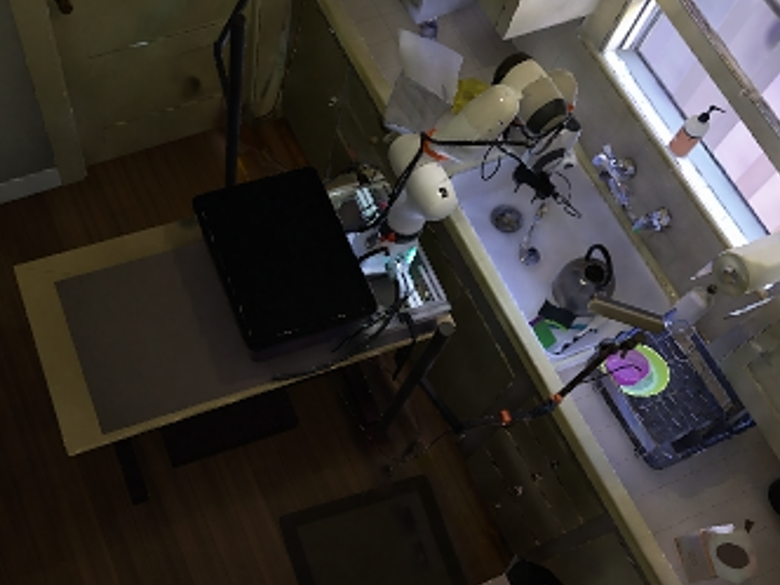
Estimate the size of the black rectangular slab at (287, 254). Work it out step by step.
Physical size ~ 39.1 cm
Opposite edges: (220, 280), (345, 232)
Apparent size = sqrt((345 - 220)**2 + (280 - 232)**2) = 134 px
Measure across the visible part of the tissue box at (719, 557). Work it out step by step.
Physical size ~ 13.3 cm
Opposite edges: (713, 526), (723, 577)
Apparent size = sqrt((723 - 713)**2 + (577 - 526)**2) = 52 px
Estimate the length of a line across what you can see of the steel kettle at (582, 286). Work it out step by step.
Physical size ~ 21.9 cm
Opposite edges: (562, 307), (610, 259)
Apparent size = sqrt((610 - 562)**2 + (307 - 259)**2) = 68 px
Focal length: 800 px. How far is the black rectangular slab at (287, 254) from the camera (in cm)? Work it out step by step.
Depth = focal length * physical size / apparent size = 800 * 39.1 / 134 = 233.4 cm
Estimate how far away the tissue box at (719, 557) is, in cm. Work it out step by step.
Depth = focal length * physical size / apparent size = 800 * 13.3 / 52 = 204.6 cm
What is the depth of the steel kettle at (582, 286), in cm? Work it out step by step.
Depth = focal length * physical size / apparent size = 800 * 21.9 / 68 = 257.6 cm
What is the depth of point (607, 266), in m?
2.492
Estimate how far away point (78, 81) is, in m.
3.149
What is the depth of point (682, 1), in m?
2.214
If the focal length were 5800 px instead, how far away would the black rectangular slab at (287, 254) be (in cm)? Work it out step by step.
Depth = focal length * physical size / apparent size = 5800 * 39.1 / 134 = 1692.4 cm
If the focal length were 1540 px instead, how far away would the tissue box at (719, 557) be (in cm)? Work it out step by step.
Depth = focal length * physical size / apparent size = 1540 * 13.3 / 52 = 393.9 cm
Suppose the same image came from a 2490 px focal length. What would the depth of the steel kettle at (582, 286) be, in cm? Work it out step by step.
Depth = focal length * physical size / apparent size = 2490 * 21.9 / 68 = 801.9 cm
